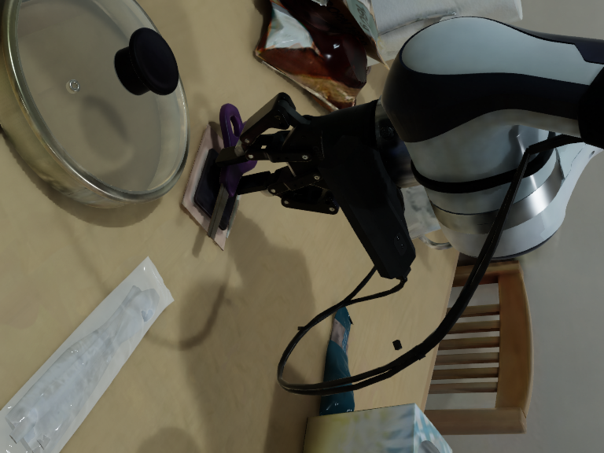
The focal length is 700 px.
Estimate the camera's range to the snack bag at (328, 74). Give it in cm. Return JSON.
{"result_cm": 97.5}

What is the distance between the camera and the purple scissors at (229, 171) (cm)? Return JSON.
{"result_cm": 70.1}

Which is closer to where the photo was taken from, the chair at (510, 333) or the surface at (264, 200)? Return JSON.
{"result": "surface at (264, 200)"}

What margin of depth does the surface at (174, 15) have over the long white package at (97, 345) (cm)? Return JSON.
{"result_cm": 23.3}

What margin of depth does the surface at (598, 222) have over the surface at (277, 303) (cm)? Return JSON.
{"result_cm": 74.0}

